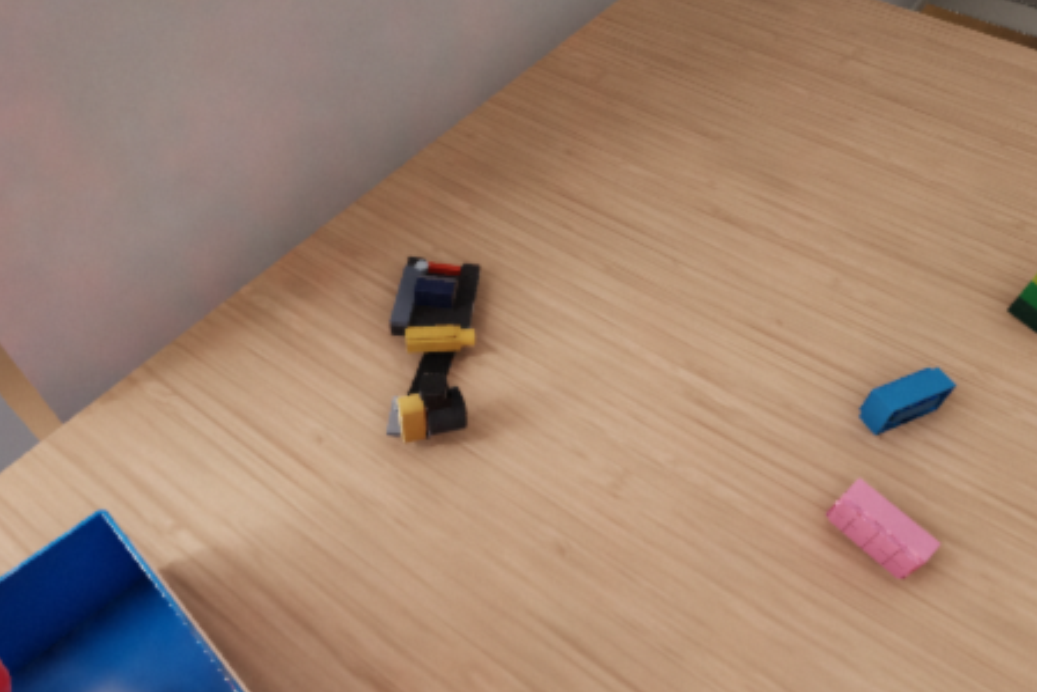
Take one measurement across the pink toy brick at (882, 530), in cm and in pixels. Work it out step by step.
Actual span ≈ 1.8 cm
Edge pixels: (865, 550), (900, 509)
Span in pixels = sqrt((900 - 865)^2 + (550 - 509)^2) = 54 px
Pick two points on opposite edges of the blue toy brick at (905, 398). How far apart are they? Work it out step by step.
Actual span ≈ 3.5 cm
Edge pixels: (860, 418), (950, 380)
Span in pixels = sqrt((950 - 860)^2 + (418 - 380)^2) = 98 px
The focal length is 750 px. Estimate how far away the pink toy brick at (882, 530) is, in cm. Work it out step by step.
Distance from the camera = focal length * actual span / span in pixels = 750 * 1.8 / 54 = 25.0 cm
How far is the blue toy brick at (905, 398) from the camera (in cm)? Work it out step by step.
Distance from the camera = focal length * actual span / span in pixels = 750 * 3.5 / 98 = 26.8 cm
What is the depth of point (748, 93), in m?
0.431
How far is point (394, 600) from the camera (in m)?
0.244
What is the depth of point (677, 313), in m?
0.324
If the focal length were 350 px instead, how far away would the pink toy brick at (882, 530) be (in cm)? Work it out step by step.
Distance from the camera = focal length * actual span / span in pixels = 350 * 1.8 / 54 = 11.7 cm
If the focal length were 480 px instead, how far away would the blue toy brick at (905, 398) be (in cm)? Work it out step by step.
Distance from the camera = focal length * actual span / span in pixels = 480 * 3.5 / 98 = 17.1 cm
